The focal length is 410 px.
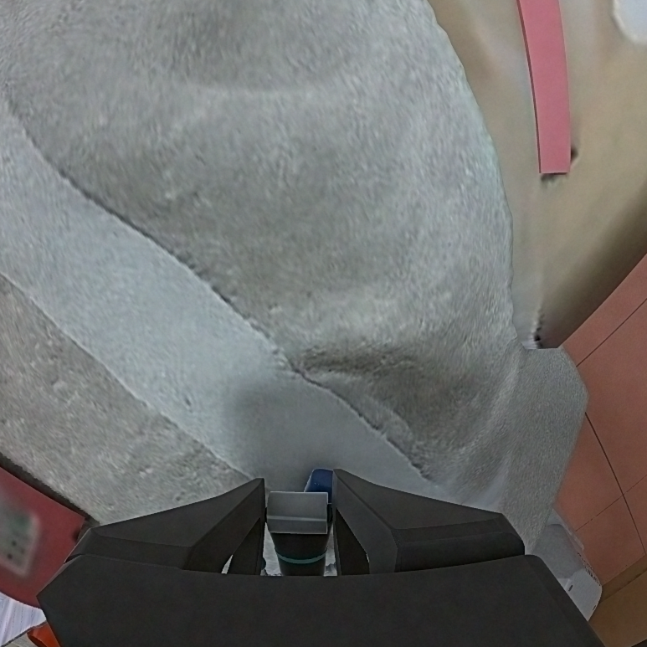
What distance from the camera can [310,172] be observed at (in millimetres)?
102

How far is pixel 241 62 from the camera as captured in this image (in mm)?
86

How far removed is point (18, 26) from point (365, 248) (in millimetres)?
134

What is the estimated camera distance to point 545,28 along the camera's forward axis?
109 mm

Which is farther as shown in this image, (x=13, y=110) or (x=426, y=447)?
(x=426, y=447)

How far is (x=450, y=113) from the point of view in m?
0.112

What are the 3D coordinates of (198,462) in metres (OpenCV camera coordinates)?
(-0.049, 0.055, 0.151)

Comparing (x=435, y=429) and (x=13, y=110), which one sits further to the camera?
(x=435, y=429)

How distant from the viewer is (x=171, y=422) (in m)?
0.141

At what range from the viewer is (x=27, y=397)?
0.138 metres

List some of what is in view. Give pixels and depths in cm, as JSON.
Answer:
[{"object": "pink strip", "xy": [543, 59], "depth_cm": 11.5}]

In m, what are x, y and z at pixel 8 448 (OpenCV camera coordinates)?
(-0.146, 0.057, 0.147)

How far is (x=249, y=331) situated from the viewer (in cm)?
13.4

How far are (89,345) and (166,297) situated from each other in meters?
0.036

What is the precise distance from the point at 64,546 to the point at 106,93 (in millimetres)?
180

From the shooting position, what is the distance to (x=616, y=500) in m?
0.944

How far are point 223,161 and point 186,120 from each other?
0.015 meters
